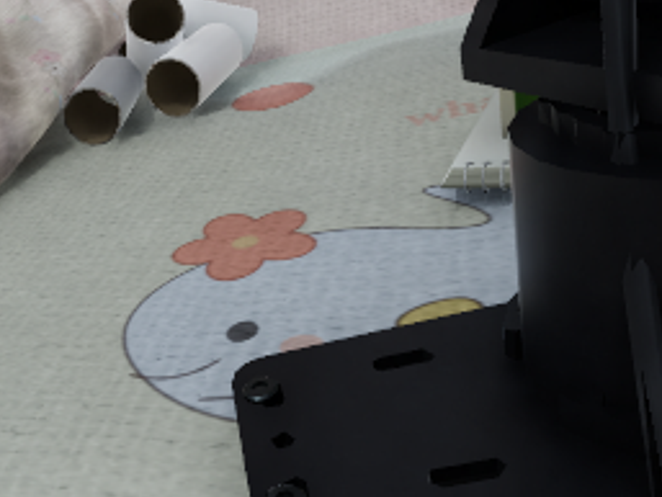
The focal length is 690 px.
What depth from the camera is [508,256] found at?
0.266 m

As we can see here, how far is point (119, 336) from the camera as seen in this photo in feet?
0.823

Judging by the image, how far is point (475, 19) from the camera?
17.1cm

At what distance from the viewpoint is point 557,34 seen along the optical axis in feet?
0.543

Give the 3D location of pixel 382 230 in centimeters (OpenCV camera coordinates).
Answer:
(1.7, -0.8, 30.0)

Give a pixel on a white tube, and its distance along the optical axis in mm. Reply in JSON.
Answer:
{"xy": [194, 68], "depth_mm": 459}

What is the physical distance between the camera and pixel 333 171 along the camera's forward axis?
1.186 feet

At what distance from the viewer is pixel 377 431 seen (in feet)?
0.554

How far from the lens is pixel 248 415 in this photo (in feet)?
0.583

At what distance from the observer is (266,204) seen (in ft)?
1.117
